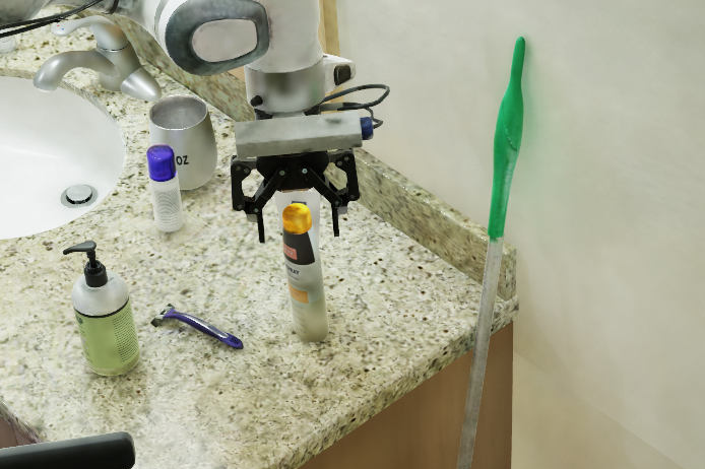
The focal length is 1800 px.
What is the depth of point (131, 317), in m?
2.139
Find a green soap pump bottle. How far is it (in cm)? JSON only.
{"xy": [112, 318], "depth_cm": 210.8}
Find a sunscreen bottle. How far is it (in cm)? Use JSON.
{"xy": [300, 291], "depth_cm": 213.7}
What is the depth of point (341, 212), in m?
2.083
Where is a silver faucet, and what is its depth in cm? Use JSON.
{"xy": [125, 60], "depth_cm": 255.6}
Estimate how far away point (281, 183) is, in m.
2.057
